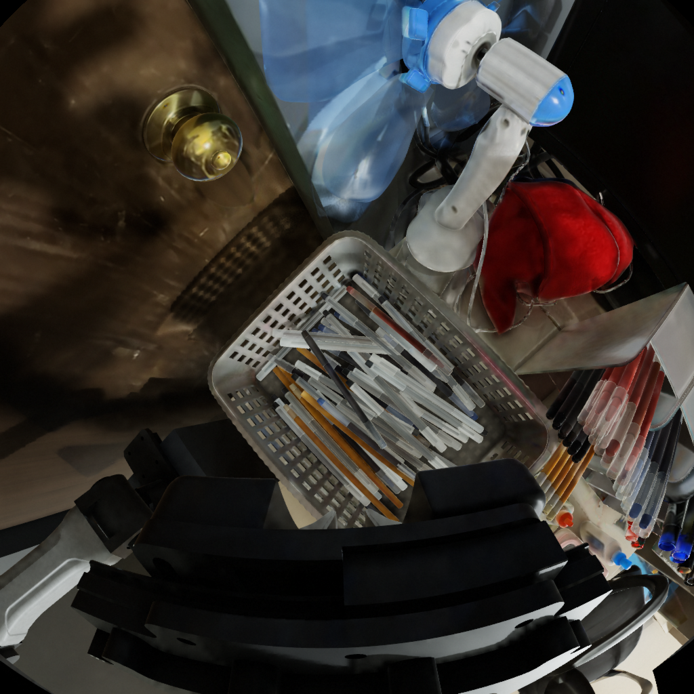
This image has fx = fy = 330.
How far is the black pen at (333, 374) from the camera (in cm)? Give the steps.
Actual span ≈ 14.1 cm
Endpoints: (303, 330), (383, 447)
Span in pixels = √((383 - 303)² + (447 - 330)²) = 142 px
Depth = focal length × actual span / span in pixels = 330 × 14.1 / 142 = 32.8 cm
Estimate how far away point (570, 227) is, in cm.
23.0
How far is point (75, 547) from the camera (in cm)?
19.2
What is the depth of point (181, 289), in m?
0.342
